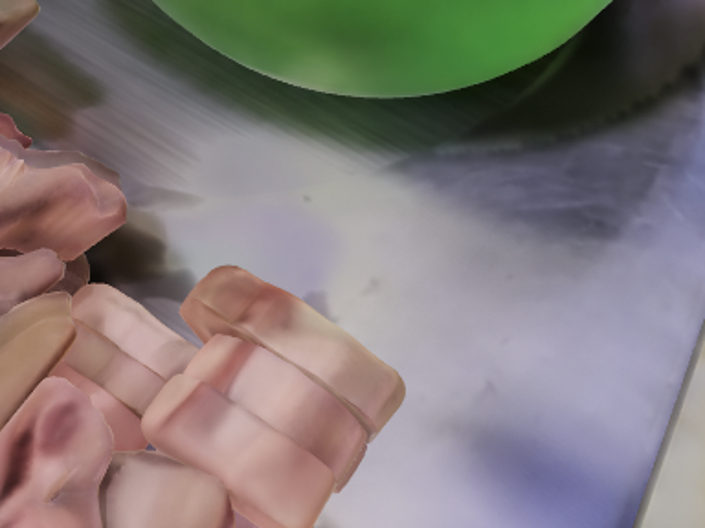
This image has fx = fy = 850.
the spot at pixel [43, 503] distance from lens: 20.9 cm.
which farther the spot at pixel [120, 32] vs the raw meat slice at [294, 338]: The spot at pixel [120, 32].
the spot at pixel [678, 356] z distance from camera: 32.2 cm.
